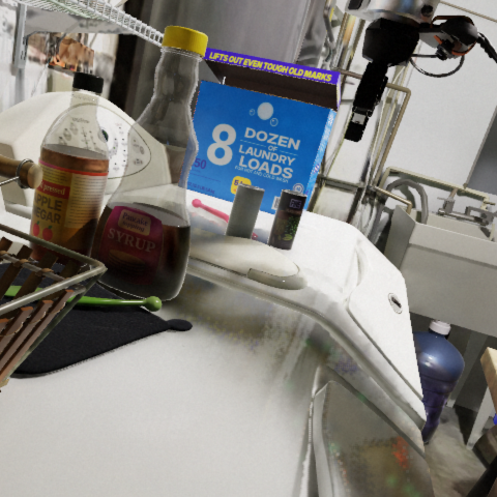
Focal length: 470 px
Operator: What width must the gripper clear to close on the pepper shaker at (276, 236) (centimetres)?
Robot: 4.0
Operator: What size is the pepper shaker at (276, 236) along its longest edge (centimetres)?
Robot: 9.7
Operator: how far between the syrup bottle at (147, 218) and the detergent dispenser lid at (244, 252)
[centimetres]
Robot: 23.5
